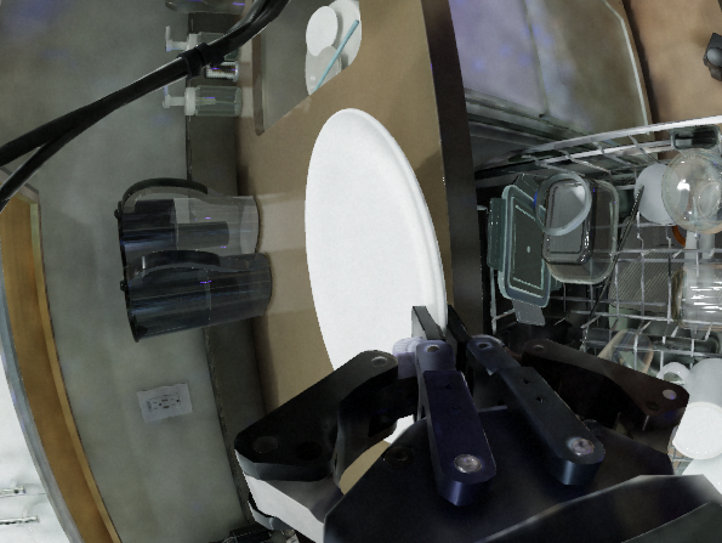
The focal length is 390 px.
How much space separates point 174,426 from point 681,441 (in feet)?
3.032

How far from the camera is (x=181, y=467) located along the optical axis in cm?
77.6

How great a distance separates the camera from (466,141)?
0.323 m

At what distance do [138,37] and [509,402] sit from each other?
973 mm

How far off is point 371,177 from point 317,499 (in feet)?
0.555

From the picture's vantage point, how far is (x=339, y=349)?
0.979 ft

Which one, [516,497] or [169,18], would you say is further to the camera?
[169,18]

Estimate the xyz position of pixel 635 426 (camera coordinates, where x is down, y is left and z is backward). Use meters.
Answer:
(0.043, -0.076, -0.085)

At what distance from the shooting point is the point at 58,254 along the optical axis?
629 mm

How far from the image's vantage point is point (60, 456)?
0.505 m

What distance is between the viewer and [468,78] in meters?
0.347

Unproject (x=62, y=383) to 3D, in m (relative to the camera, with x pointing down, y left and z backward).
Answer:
(0.229, 0.606, -0.613)

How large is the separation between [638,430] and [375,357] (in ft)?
0.272

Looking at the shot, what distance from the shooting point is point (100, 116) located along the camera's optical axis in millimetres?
78

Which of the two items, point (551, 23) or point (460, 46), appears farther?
point (551, 23)

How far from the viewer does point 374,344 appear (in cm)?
24.6

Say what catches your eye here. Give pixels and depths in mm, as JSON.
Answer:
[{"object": "dishwasher rack", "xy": [704, 345], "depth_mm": 362}, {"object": "white mug", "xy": [706, 390], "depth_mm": 295}, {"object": "glass food box", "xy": [563, 260], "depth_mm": 448}, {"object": "black water pitcher", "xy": [198, 280], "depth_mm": 606}, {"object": "white plate", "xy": [348, 208], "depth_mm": 251}]

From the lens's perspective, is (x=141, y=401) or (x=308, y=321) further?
(x=141, y=401)
